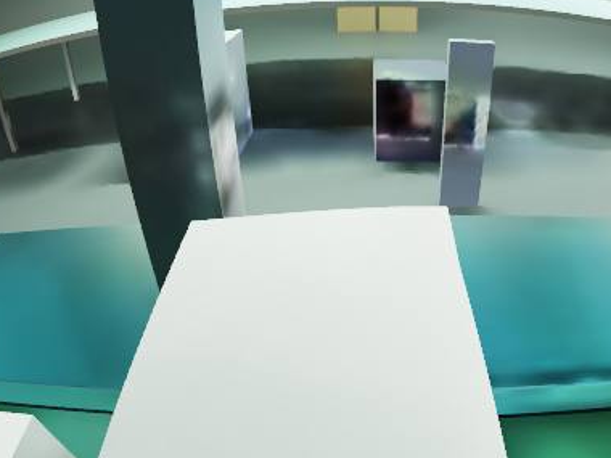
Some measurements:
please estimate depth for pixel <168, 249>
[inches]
13.4 inches.
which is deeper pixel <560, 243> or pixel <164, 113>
Pixel <560, 243>.
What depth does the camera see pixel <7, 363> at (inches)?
22.0 inches.
